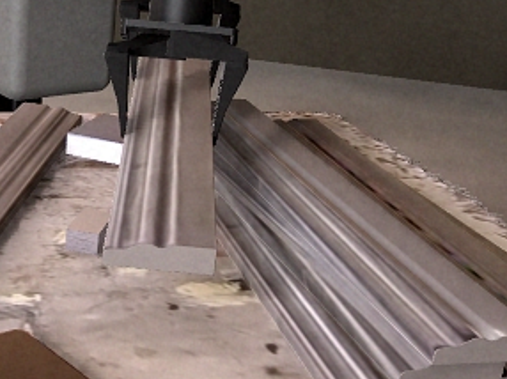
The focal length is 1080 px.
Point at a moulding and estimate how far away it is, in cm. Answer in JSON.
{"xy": [172, 94], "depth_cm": 108.3}
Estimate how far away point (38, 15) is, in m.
1.36
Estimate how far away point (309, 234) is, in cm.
90.4
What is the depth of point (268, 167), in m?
1.04
